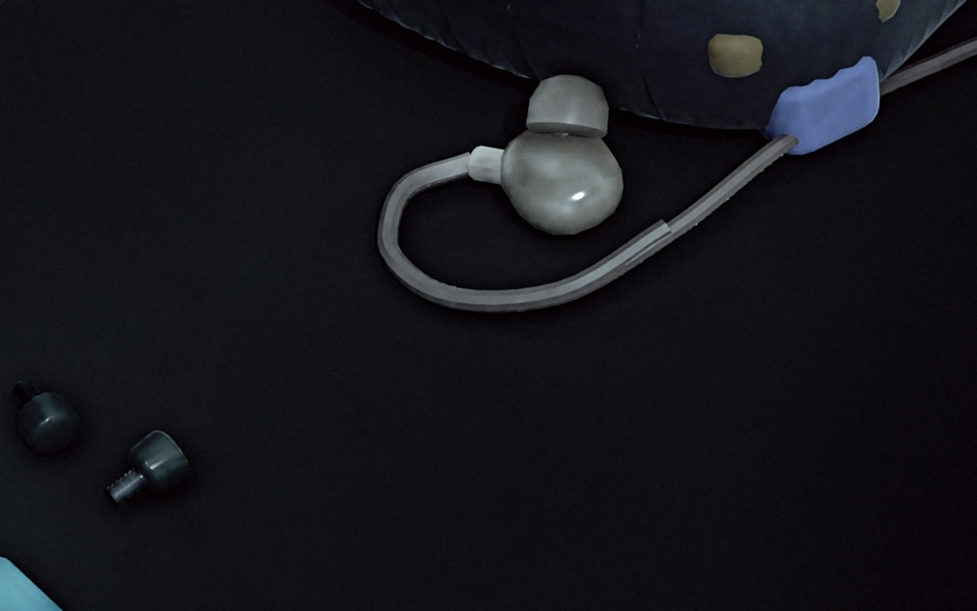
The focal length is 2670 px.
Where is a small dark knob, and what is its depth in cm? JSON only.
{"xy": [149, 466], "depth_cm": 38.4}
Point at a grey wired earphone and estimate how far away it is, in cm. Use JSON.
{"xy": [551, 185], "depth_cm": 40.4}
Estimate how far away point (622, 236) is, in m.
0.410
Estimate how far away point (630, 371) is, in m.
0.392
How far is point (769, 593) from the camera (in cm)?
36.3
